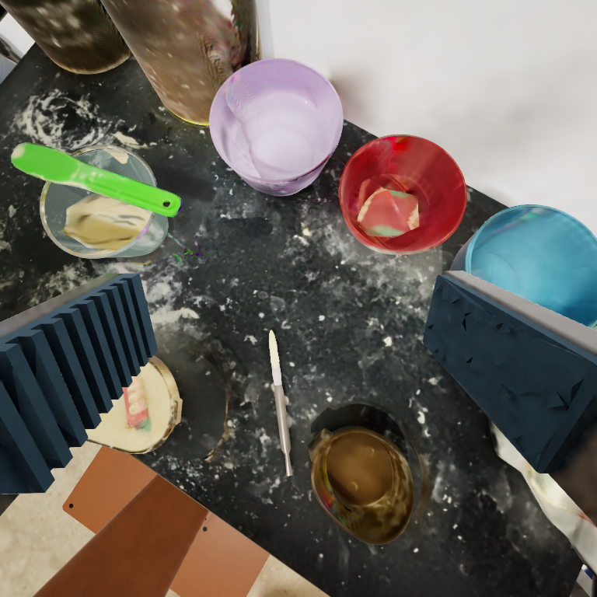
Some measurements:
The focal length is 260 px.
(1) what's the real distance the point at (x=183, y=68) to the green plastic spatula at pixel (x=26, y=155)
Solution: 5.9 in
(2) Range to the green plastic spatula at pixel (x=26, y=155)?
Solution: 8.6 in
(3) Tell me the distance from the viewpoint to the round brown container at pixel (x=370, y=483).
Solution: 9.3 in
(4) Please determine how far apart the pinkish-red chunk at pixel (x=399, y=218) and the point at (x=262, y=56) are.
Solution: 8.6 in
(5) Quick one: depth of the pinkish-red chunk at pixel (x=399, y=218)?
Solution: 9.4 in
(6) Depth check: is the point at (x=504, y=213) in front of the point at (x=149, y=531) from the camera's point of view?
Solution: yes
